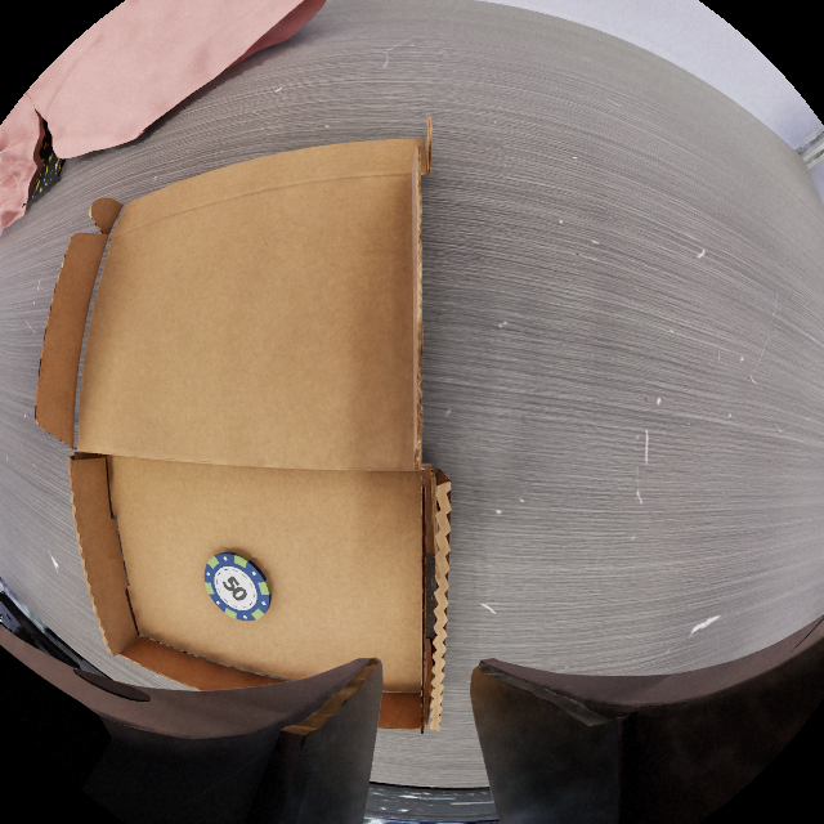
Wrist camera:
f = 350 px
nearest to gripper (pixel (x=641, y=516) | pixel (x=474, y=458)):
pixel (x=474, y=458)
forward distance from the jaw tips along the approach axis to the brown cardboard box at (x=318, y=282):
7 centimetres
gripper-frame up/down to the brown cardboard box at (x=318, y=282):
10 centimetres up
